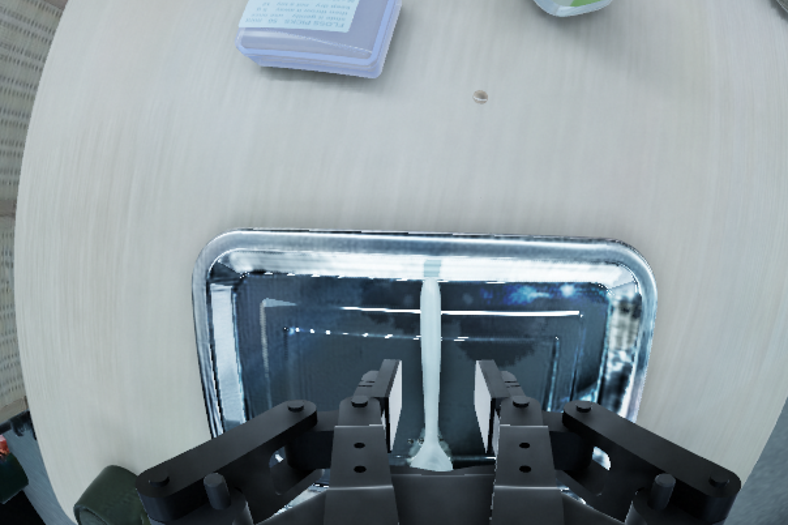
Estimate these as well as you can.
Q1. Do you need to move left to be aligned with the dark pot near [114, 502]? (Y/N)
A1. Y.

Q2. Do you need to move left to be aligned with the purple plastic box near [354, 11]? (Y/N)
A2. Y.

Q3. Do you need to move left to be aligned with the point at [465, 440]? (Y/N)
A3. N.

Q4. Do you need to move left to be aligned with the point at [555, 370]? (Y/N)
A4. N.

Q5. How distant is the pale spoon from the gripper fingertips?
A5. 56 millimeters.

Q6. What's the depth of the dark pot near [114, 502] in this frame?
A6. 181 millimeters.

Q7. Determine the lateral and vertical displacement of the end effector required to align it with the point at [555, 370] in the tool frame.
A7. Right: 67 millimeters, down: 18 millimeters.

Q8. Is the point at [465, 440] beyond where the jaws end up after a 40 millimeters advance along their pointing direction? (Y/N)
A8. Y.

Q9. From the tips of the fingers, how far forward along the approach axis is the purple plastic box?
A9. 26 millimeters.

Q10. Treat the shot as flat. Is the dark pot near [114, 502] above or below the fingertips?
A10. Below.

